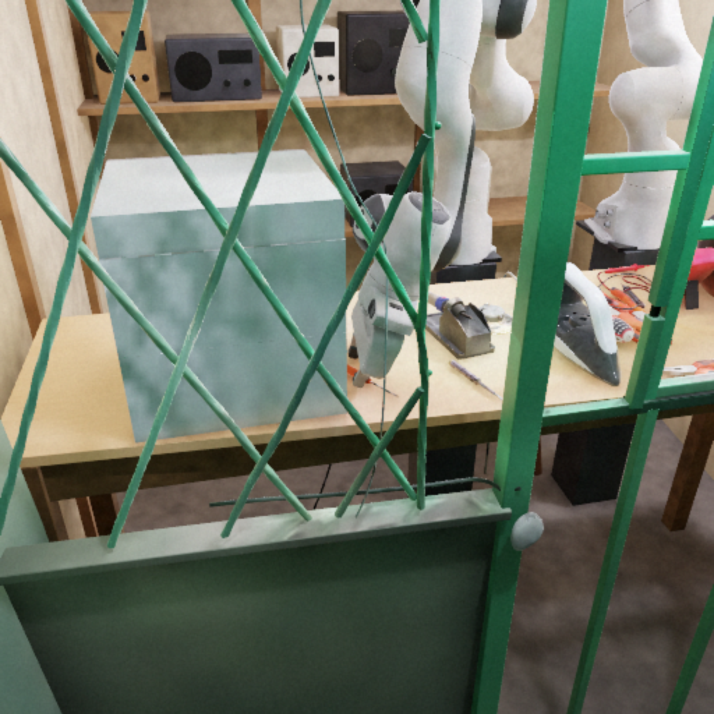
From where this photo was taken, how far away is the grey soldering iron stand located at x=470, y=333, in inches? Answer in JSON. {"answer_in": 44.8}
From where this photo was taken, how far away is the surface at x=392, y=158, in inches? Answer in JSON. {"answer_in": 103.8}
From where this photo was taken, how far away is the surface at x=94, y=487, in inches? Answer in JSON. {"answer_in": 38.5}
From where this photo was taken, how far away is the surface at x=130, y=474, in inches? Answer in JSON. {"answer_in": 38.6}
